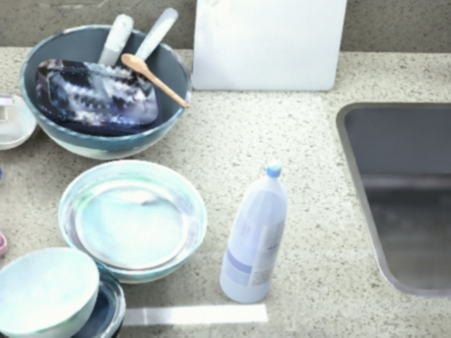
Question: How much is the distance from the pale bowl located at (25, 294) to the white spatula located at (145, 51)?
A: 0.5 m
B: 0.3 m
Answer: A: 0.5 m

